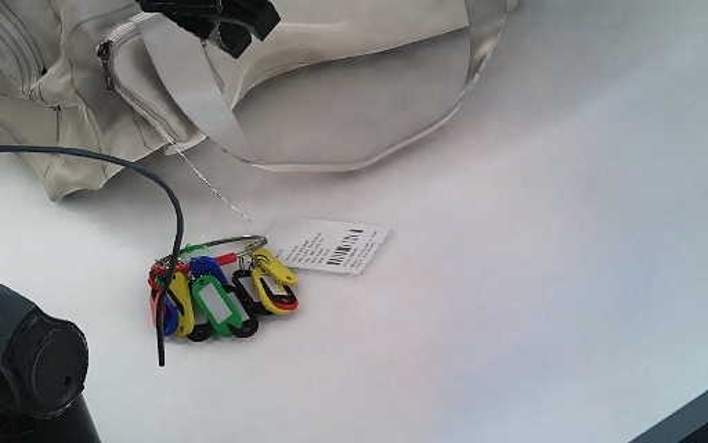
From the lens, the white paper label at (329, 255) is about 1.99 meters away.
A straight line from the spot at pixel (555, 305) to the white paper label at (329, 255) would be 0.18 meters long.
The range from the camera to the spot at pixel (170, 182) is 2.12 meters.
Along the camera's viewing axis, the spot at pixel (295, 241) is 2.01 meters out.
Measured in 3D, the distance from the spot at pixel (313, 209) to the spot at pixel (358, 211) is 0.04 meters.
